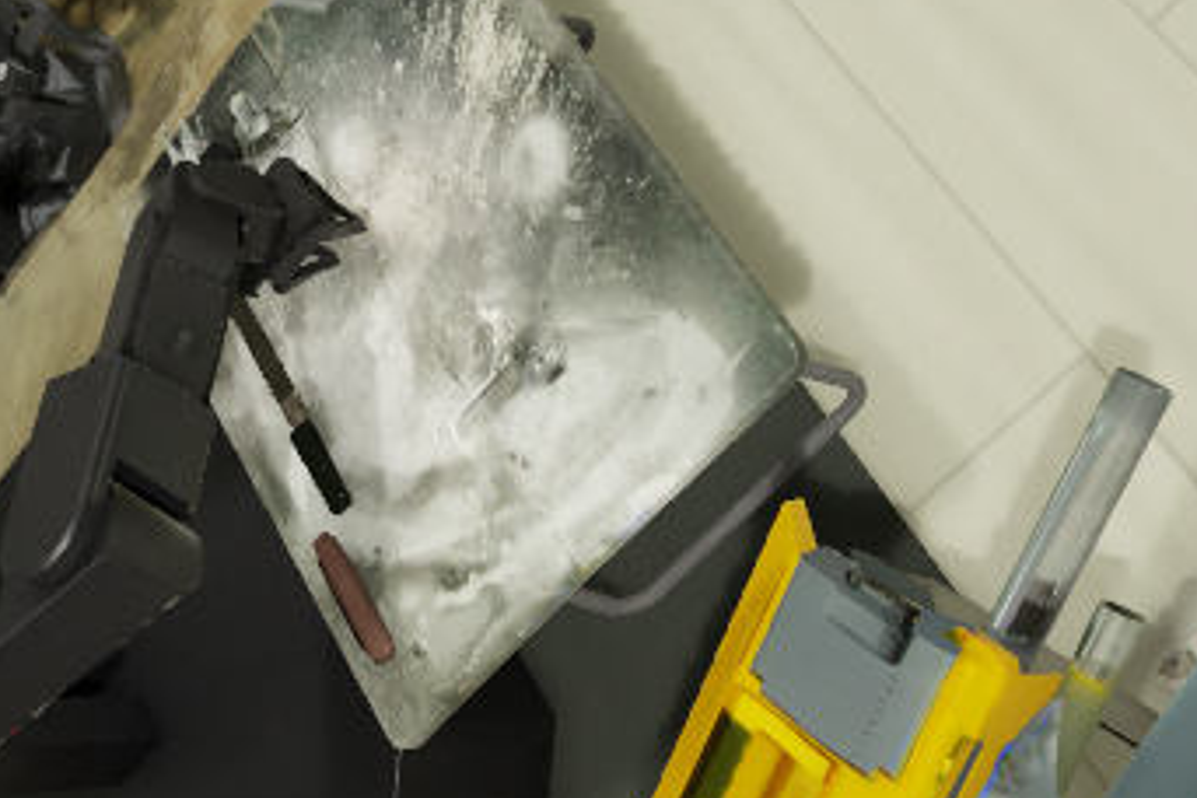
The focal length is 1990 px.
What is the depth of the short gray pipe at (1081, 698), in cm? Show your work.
True size ≈ 10.9 cm
Edges: (1057, 750), (1125, 606)
Size in the image = √((1125 − 1057)² + (750 − 606)²) = 159 px
Depth = focal length × true size / size in the image = 1990 × 10.9 / 159 = 136.4 cm
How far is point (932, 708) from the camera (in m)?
1.36
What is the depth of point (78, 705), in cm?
186.6
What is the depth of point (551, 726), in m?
1.82
